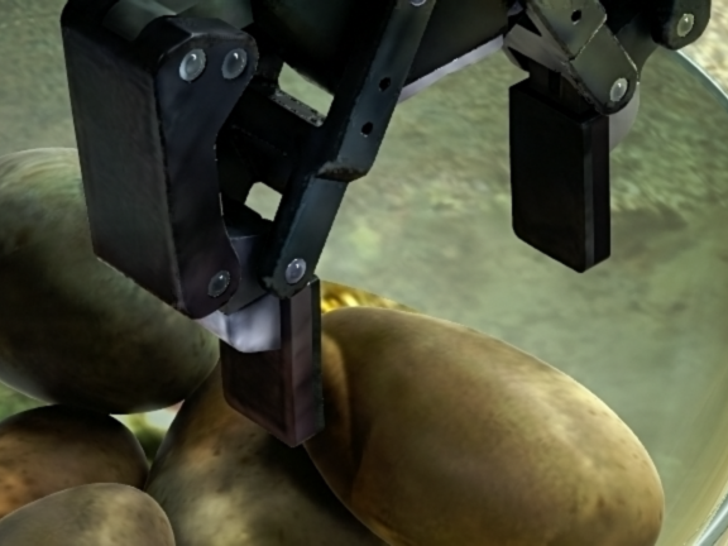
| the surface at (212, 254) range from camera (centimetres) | 58.3 |
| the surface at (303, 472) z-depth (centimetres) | 67.5 |
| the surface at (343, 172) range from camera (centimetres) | 59.4 |
